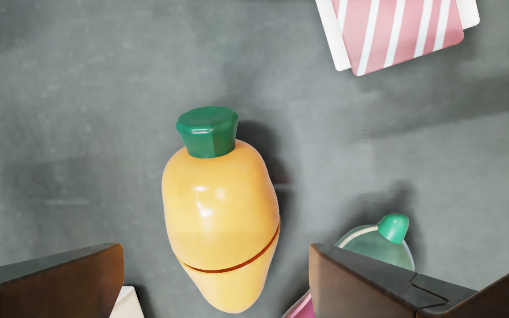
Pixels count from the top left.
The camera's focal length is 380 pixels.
how wide is the orange toy carrot at (206, 225), more than 6 cm?
No
What's your best estimate of how long the orange toy carrot at (206, 225) is? I need it in centimeters. Number only.
5.2
